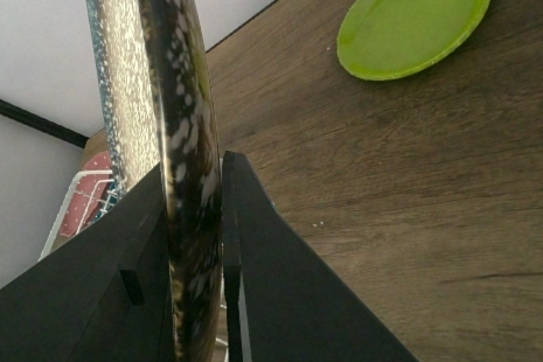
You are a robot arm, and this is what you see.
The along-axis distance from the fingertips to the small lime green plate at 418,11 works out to 29.8 cm.
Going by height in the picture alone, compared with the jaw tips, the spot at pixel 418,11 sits higher.
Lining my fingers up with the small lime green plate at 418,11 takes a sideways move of 20.3 cm to the right.
